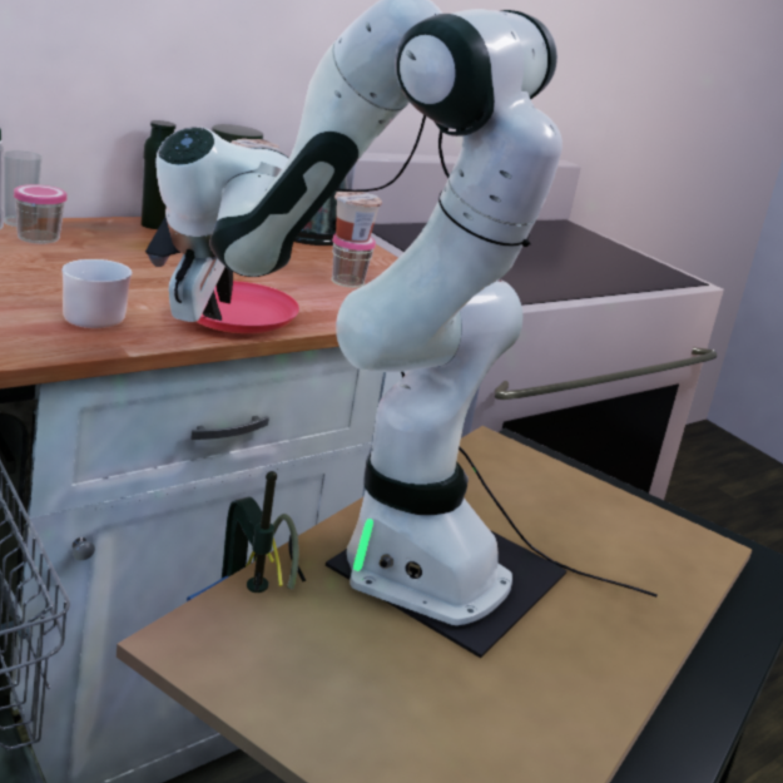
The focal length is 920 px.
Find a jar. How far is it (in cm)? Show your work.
Pixel: (40, 227)
Edge pixels: (40, 185), (40, 244)
Span in pixels = 244 - 185 = 59 px
True span ≈ 11.1 cm
Depth = focal length · true span / span in pixels = 920 · 11.1 / 59 = 173.1 cm
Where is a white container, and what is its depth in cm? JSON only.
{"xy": [105, 290], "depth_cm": 137.1}
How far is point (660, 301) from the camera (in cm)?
214.2
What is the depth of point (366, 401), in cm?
169.2
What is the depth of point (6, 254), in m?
1.597
